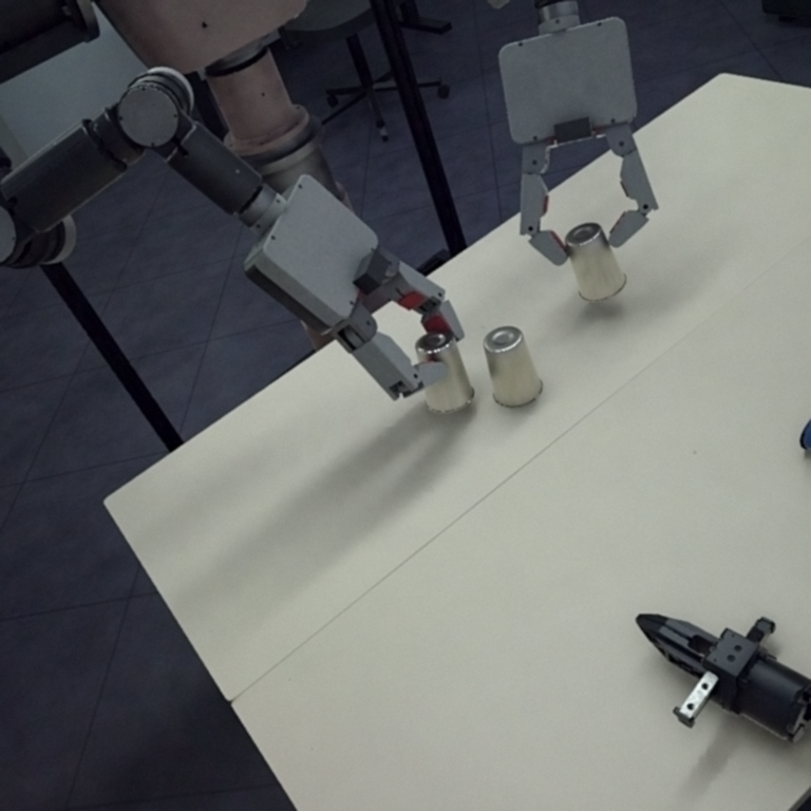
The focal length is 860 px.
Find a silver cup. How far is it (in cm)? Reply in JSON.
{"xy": [508, 366], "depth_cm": 97.4}
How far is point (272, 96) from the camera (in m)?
1.236
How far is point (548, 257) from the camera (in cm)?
104.0
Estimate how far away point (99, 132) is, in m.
0.859
